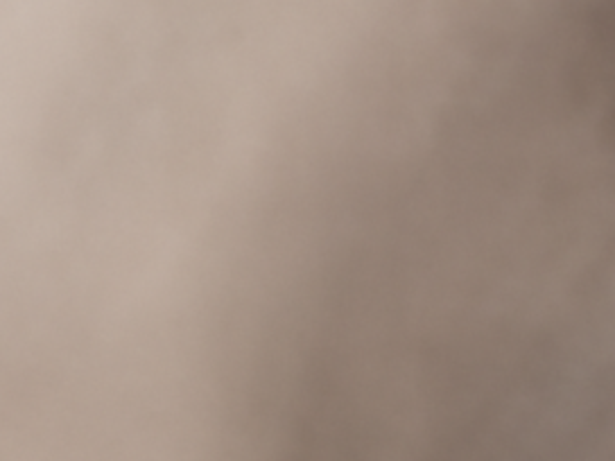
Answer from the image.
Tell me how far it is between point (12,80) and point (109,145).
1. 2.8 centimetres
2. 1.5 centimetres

2.

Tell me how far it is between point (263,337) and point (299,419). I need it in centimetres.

1.5 centimetres.

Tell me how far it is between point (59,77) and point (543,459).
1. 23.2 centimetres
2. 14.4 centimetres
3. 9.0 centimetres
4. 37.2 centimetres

3.

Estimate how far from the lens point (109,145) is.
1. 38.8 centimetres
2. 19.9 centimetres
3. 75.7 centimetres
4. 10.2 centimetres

4.

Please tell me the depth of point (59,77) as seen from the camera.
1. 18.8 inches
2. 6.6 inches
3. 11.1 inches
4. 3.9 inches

4.

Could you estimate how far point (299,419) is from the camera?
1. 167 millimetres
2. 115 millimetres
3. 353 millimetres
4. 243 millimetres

2.

